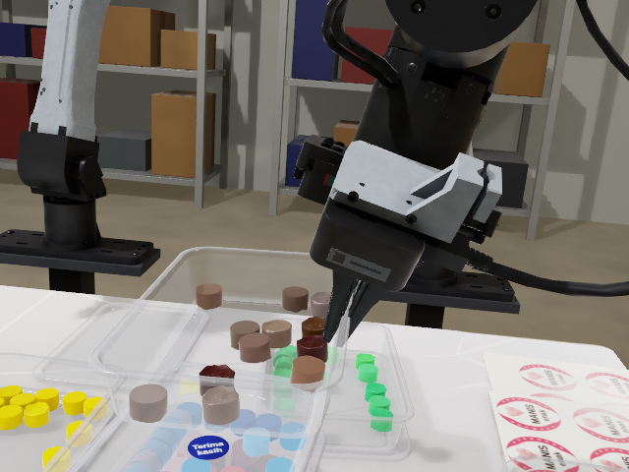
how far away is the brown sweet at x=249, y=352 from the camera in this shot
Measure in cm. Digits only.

35.2

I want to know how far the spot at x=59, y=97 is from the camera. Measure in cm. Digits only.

75.1

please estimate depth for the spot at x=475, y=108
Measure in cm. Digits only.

31.0

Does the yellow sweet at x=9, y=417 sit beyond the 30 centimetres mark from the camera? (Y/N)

Y

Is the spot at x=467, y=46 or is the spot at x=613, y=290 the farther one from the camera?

spot at x=613, y=290

